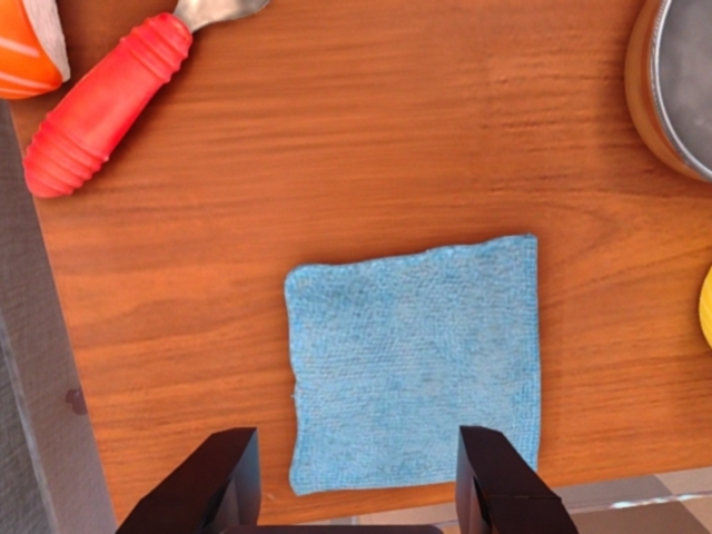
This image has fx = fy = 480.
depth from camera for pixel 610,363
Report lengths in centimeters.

Maybe 20.3 centimeters.

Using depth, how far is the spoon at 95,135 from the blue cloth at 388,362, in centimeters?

The distance is about 13.4 centimeters.

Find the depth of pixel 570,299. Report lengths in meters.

It's about 0.197 meters away.

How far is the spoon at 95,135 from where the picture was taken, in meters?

That's 0.171 meters.

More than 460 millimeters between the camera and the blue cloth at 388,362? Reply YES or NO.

NO

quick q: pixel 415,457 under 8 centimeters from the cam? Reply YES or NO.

NO

